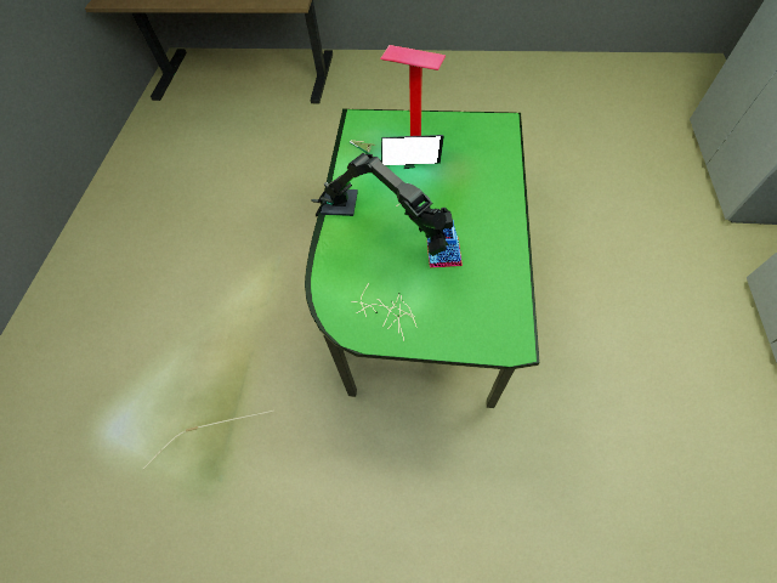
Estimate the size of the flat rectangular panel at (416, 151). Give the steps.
True size ~ 26.7 cm
Opposite edges: (381, 153), (441, 150)
Size in the image = sqrt((441 - 381)**2 + (153 - 150)**2) = 60 px
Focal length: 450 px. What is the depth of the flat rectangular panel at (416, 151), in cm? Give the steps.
Distance from the camera = focal length * true size / size in the image = 450 * 26.7 / 60 = 200.2 cm
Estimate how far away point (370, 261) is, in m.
1.780
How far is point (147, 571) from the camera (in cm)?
192.9
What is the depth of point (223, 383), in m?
2.346
